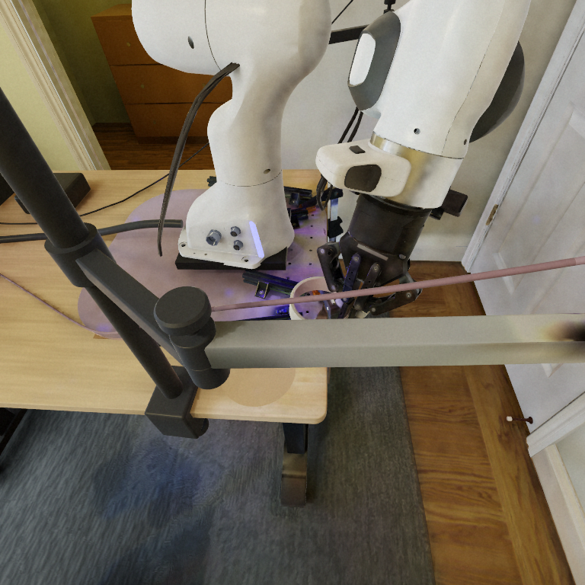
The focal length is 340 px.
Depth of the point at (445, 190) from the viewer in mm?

317 millimeters

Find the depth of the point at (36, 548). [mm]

1041 millimeters

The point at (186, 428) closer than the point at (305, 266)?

Yes

